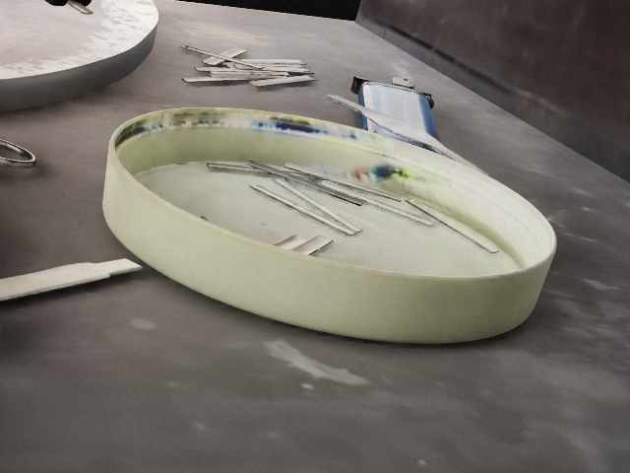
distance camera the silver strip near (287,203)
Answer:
364 mm.
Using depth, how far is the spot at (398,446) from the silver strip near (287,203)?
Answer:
114 mm.
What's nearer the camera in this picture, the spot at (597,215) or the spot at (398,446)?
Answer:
The spot at (398,446).
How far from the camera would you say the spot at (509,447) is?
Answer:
272 mm.
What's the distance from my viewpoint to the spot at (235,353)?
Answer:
284 mm.
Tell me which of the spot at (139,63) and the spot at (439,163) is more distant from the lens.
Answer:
The spot at (139,63).
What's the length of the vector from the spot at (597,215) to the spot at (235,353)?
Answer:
178 mm.
